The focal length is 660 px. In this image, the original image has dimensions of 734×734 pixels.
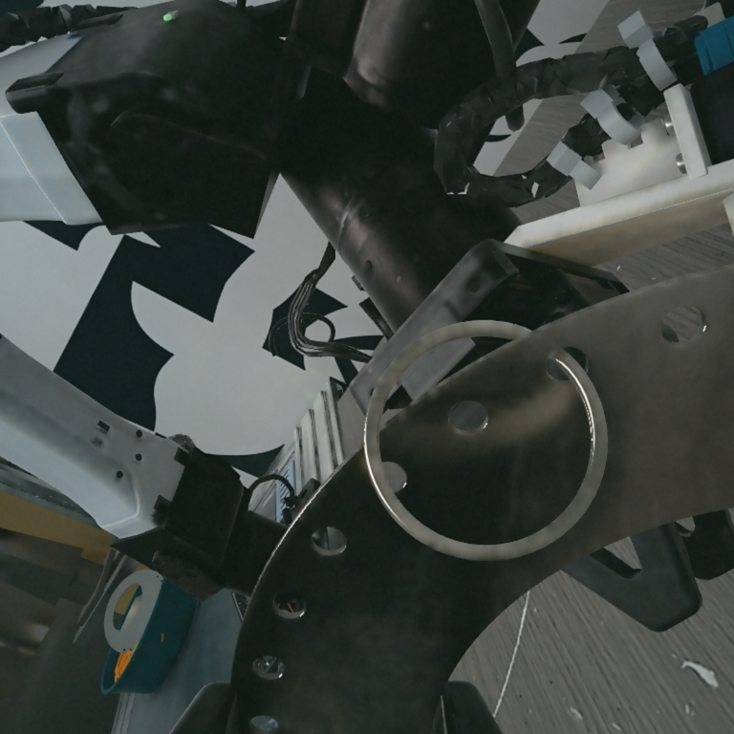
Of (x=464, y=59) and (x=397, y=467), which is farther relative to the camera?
(x=397, y=467)

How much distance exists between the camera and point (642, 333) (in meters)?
0.065

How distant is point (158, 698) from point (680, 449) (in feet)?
2.921

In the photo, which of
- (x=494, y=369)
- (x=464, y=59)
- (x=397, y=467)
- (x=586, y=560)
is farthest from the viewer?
(x=397, y=467)

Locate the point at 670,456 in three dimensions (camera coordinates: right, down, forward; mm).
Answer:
(32, 10, 70)

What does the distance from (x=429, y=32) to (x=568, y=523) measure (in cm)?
17.0

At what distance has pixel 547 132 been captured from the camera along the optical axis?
609mm

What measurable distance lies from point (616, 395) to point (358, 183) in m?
0.176

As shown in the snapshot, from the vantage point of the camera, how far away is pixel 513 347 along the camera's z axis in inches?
2.61

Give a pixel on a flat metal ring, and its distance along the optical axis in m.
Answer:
(394,633), 0.083 m

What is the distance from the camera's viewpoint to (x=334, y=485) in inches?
2.93

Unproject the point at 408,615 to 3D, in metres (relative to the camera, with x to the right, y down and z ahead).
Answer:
(0.005, 0.031, 0.082)

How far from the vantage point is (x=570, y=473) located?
7.2 cm

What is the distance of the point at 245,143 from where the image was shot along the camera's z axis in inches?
8.52

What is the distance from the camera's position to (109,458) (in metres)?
0.428

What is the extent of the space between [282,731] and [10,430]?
0.362m

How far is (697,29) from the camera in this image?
181 mm

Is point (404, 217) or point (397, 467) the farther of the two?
point (397, 467)
